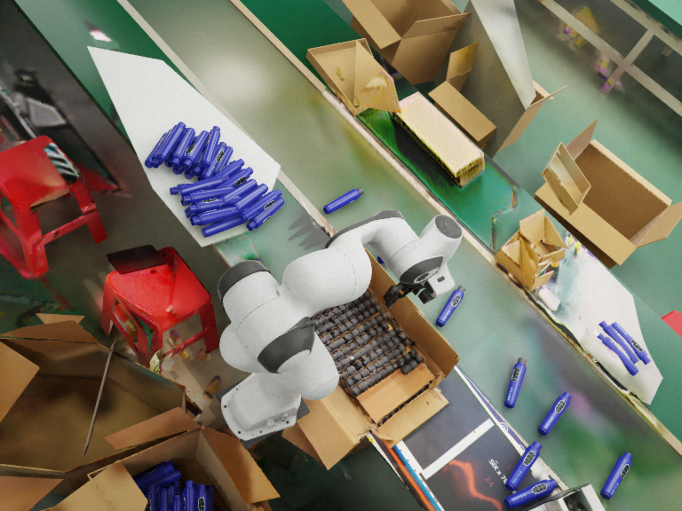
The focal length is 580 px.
How far does the camera sit from the brown cardboard box at (527, 240)?

~2.20 metres.

The red stool at (145, 294) is how far from the surface at (516, 462)?

~1.34 metres.

Camera-to-red stool at (145, 294) range?

~2.03 metres.

Guess how far the long cardboard slab at (455, 146) is from the lens.

~2.35 metres.

What distance is the surface at (186, 463) from the camera at?

~2.16 metres.

distance the surface at (13, 359) and the brown cardboard box at (527, 240)

~1.85 metres.

